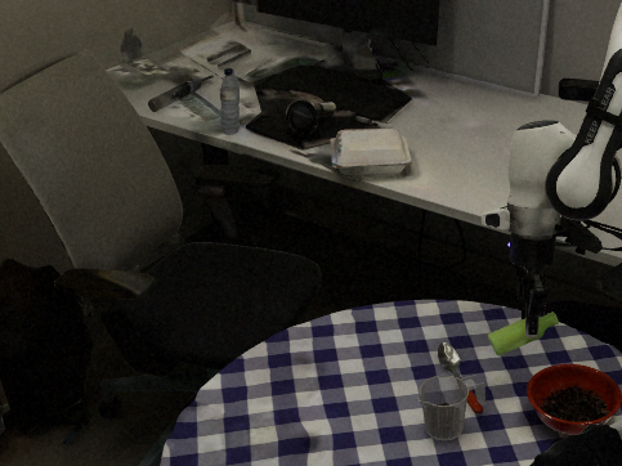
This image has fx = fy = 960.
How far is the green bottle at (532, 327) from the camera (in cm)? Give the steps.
True size ≈ 12.1 cm
Endpoints: (492, 345), (557, 317)
Size in pixels = √((557 − 492)² + (345 − 317)²) = 71 px
Distance from the camera = focal length × true size / size in pixels = 960 × 12.1 / 71 = 163.6 cm
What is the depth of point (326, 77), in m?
2.997
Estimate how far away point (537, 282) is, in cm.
156.4
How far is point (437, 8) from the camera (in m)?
2.800
